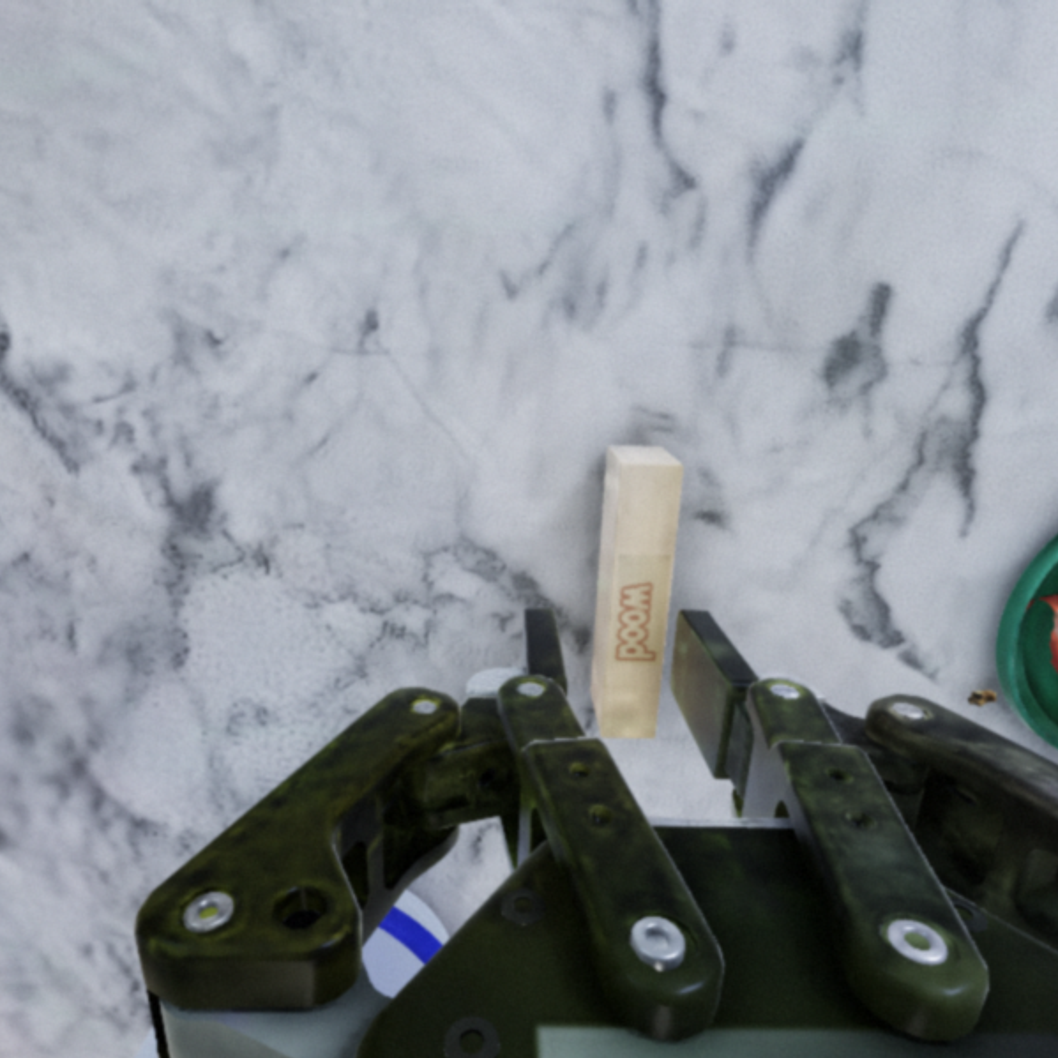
1. What's the real length of the wooden block seen at (631, 691), longest dimension?
close to 7.7 cm
2. Could you estimate how far the wooden block seen at (631, 691) is from the camera?
18.6 cm from the camera.
